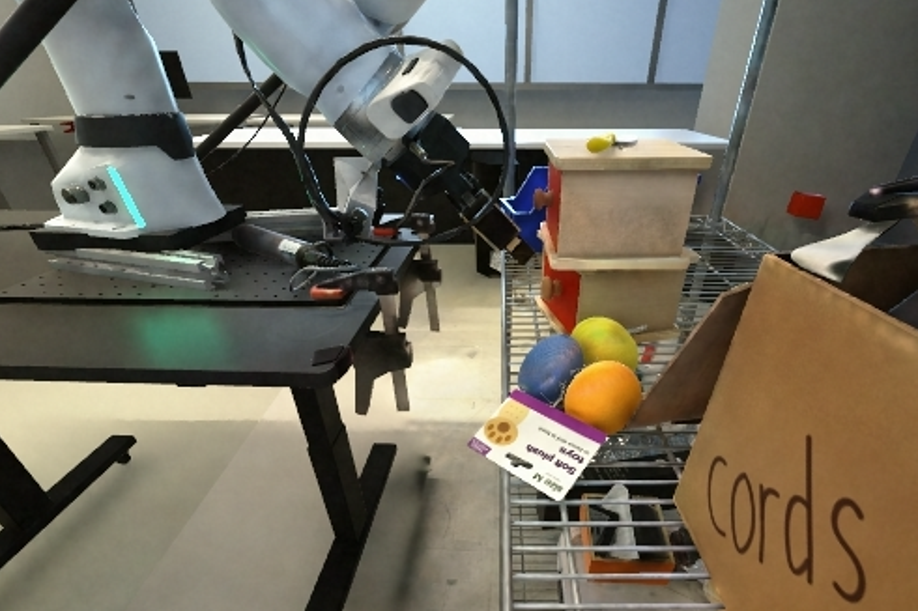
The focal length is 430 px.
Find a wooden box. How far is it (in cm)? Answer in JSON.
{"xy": [606, 230], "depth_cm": 44.8}
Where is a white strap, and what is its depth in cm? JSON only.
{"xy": [817, 260], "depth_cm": 20.5}
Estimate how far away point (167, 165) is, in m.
0.579
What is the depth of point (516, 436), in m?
0.382
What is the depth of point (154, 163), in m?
0.569
